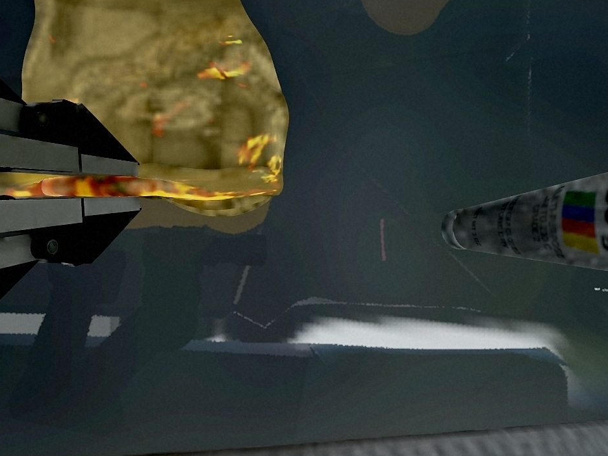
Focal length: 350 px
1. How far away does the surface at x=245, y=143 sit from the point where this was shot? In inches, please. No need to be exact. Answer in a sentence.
The estimated depth of the surface at x=245, y=143 from the camera is 9 inches.
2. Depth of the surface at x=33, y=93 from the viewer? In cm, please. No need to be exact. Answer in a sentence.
The distance between the lens and the surface at x=33, y=93 is 22 centimetres.
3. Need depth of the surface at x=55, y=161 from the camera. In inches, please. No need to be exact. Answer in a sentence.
Looking through the camera, the surface at x=55, y=161 is about 4 inches away.
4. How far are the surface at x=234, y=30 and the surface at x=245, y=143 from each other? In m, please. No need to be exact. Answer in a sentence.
The straight-line distance between the surface at x=234, y=30 and the surface at x=245, y=143 is 0.08 metres.
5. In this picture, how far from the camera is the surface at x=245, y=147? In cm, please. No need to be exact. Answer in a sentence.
The z-distance from the camera to the surface at x=245, y=147 is 22 centimetres.
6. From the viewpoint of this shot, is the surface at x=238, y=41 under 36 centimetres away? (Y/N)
Y
